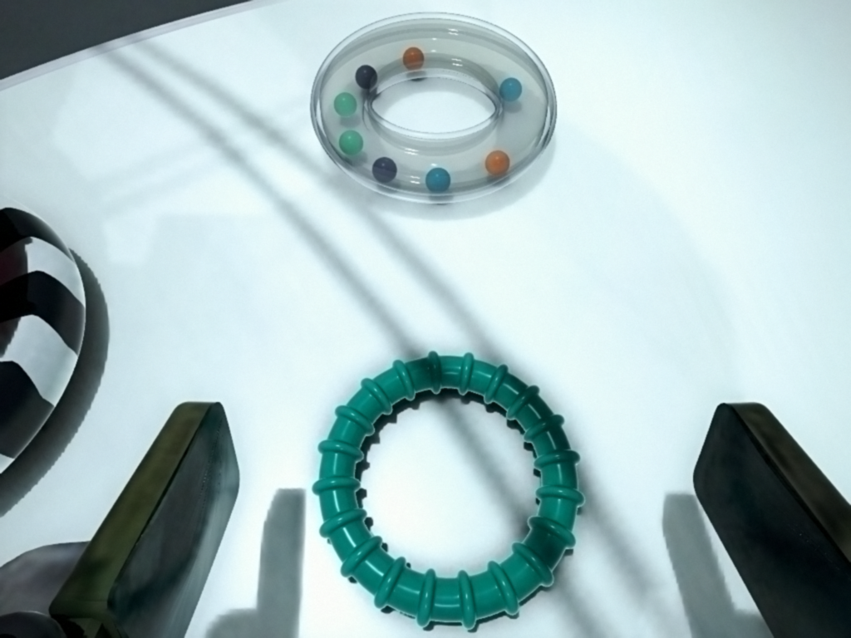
To get my fingers lined up with the clear ring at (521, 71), which way and how far do I move sideways? Reply in plain English.
Answer: 24 mm to the right to line up with the clear ring.
Report the horizontal and vertical correction that brings the gripper in line with the surface at (602, 21). Reply in plain English.
Answer: Shift 68 mm to the right and 61 mm up.
Using the camera on my hand, how far up or down is the clear ring from where I point? Reply in plain English.
Answer: 48 mm up in the wrist view.
Looking down the gripper's axis, how far ahead of the tips is the clear ring? Reply in plain English.
Answer: It's 108 mm.
Tell me how far the end effector's fingertips are from the surface at (101, 274). Reply in plain English.
Answer: 120 mm.
How far in the gripper's pointing direction does the surface at (833, 349) lie beyond the fingertips? Reply in plain English.
Answer: 41 mm in the pointing direction.
What's the sideways correction so the jaws line up with the surface at (833, 349)? Reply in plain English.
Answer: My estimate is 109 mm to the right.
